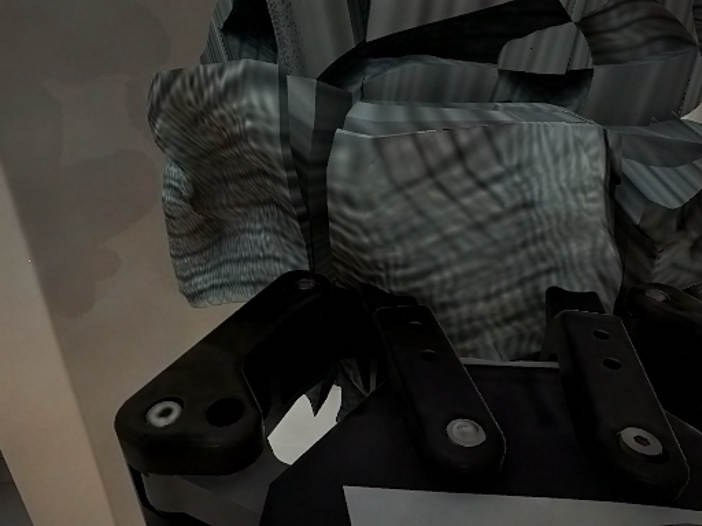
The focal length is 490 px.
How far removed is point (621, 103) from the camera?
0.542ft

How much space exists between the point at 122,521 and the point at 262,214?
24.6 centimetres

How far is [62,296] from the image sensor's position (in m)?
0.22

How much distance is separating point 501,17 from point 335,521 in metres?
0.17

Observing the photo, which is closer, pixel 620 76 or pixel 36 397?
pixel 620 76

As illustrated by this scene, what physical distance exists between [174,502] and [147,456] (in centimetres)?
1.1

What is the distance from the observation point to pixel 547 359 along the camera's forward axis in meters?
0.10

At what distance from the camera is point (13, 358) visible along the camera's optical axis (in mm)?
226

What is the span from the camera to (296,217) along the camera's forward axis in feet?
0.40

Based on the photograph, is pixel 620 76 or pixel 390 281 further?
pixel 620 76

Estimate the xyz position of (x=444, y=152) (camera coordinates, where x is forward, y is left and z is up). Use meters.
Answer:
(0.113, -0.022, 0.026)

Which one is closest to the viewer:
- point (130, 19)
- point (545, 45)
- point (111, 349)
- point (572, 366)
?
point (572, 366)

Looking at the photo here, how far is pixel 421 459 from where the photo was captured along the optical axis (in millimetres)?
73

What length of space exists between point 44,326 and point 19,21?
12.3 cm

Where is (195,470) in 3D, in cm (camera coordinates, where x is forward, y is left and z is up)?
(7.9, 2.5, -3.3)

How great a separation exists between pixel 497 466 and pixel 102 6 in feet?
0.75

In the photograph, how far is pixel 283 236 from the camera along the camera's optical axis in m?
0.13

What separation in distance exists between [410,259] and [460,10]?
0.10 meters

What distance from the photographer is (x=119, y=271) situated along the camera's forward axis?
0.24 meters

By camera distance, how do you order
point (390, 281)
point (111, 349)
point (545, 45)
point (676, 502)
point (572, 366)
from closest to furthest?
point (676, 502)
point (572, 366)
point (390, 281)
point (545, 45)
point (111, 349)

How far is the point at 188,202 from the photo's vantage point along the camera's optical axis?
0.15 m

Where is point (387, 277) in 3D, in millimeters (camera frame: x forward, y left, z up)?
(113, -8, -3)

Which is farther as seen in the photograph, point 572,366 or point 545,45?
point 545,45
